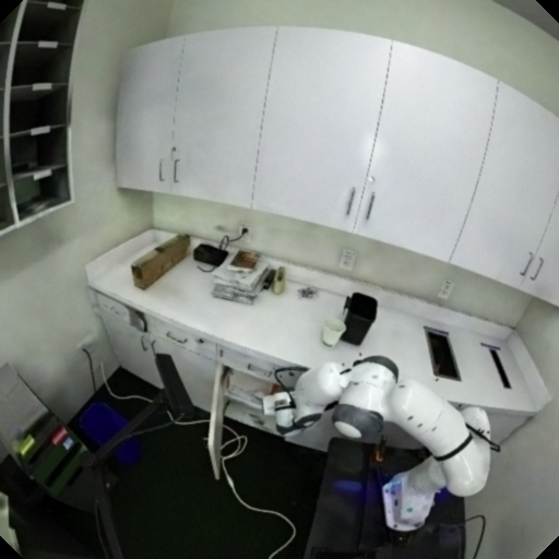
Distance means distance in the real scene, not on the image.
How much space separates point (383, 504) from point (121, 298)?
1403mm

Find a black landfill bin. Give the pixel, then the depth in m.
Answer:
(355, 320), 1.029 m

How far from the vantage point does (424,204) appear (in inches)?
33.14

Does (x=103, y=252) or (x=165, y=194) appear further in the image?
(x=165, y=194)

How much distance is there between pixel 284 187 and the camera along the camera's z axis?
974 millimetres

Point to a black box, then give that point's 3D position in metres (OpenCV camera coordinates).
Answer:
(207, 253), at (-0.418, -0.150, 1.483)

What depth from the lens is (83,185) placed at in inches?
38.57

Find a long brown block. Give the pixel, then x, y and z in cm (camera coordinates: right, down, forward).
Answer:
(155, 270), at (-65.0, -4.9, 126.6)

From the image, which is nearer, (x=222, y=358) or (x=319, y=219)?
(x=319, y=219)

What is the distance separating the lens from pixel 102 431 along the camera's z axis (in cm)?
114.7

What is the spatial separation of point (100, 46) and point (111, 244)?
43.68 inches

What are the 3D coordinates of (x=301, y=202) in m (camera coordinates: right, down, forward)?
(0.087, -0.299, 0.984)

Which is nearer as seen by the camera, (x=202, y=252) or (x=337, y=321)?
(x=337, y=321)

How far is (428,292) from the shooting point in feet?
4.302

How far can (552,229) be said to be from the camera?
0.661 m

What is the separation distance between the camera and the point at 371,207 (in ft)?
2.995

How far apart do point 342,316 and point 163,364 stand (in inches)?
38.14

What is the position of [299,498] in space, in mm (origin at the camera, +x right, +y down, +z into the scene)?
(109, 1182, 1061)

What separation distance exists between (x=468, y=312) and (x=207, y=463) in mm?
1800

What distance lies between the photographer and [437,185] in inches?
31.16

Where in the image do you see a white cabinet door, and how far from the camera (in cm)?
[212, 441], 82.0 cm
